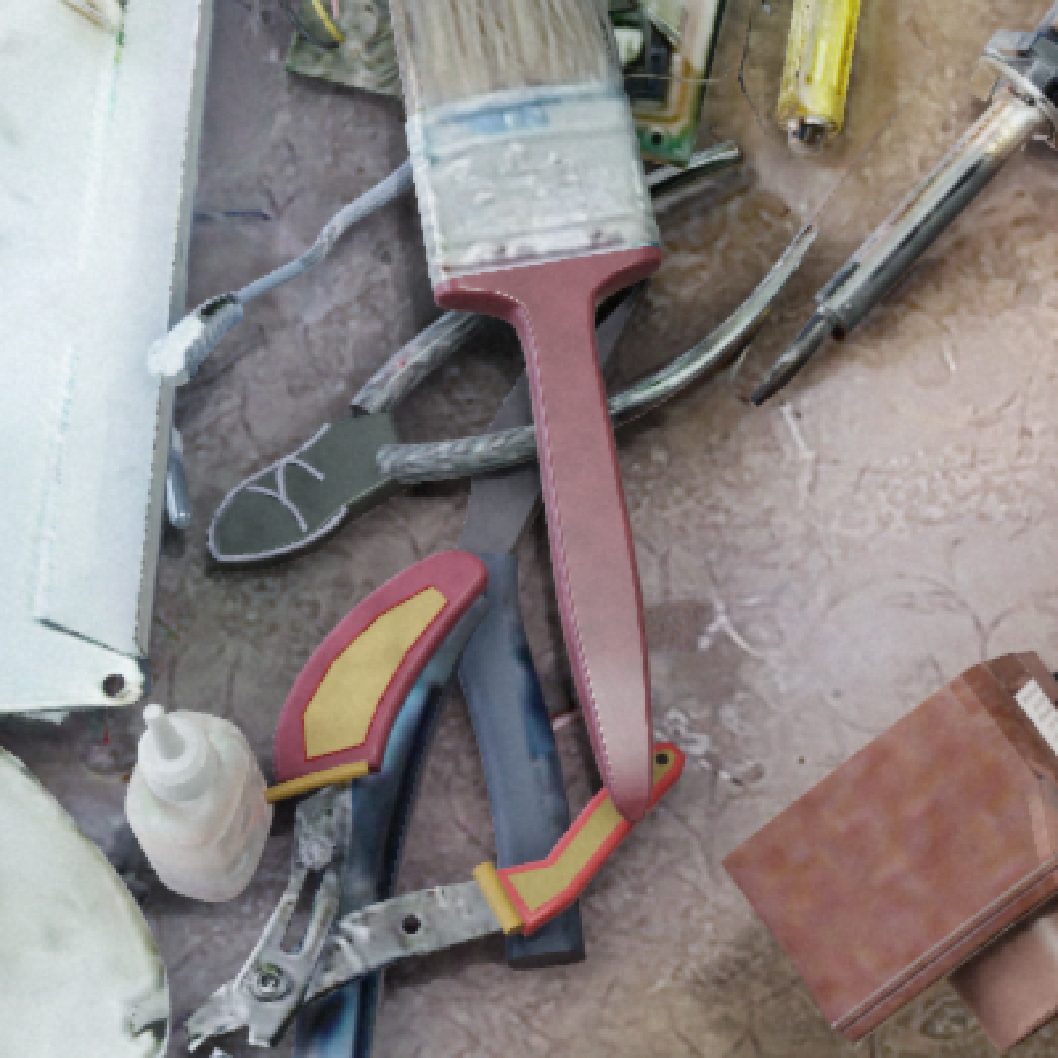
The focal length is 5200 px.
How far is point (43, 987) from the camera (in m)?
1.26
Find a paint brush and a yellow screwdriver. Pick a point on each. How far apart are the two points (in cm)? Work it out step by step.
Paint brush: pixel (503, 93), depth ~ 131.8 cm
Yellow screwdriver: pixel (831, 62), depth ~ 134.8 cm
Offset in the image plane ~ 8.4 cm
Depth offset = 134.8 - 131.8 = 3.0 cm
Distance = sqrt(offset in the image plane**2 + depth offset**2) = sqrt(8.4**2 + 3.0**2) = 8.9 cm
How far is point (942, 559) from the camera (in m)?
1.31
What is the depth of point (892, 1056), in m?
1.27
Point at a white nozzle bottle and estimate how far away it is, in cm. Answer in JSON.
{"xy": [183, 839], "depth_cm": 124.1}
